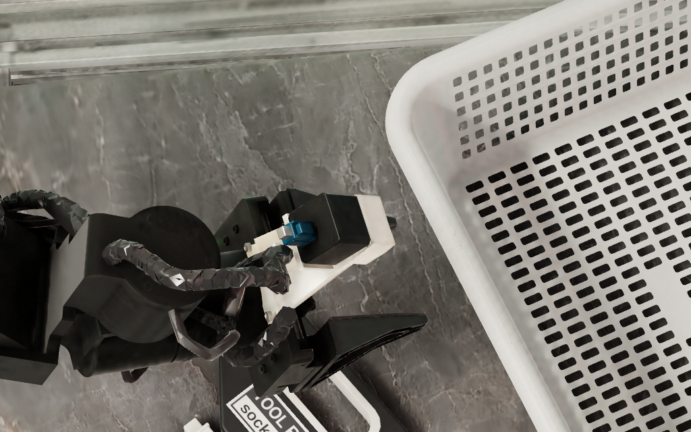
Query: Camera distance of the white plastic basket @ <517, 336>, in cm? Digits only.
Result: 142
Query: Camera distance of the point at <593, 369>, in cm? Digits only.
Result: 153
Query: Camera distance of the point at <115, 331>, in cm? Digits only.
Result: 131
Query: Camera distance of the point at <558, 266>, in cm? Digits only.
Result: 155
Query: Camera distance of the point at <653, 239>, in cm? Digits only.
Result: 155
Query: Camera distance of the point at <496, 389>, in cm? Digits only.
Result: 152
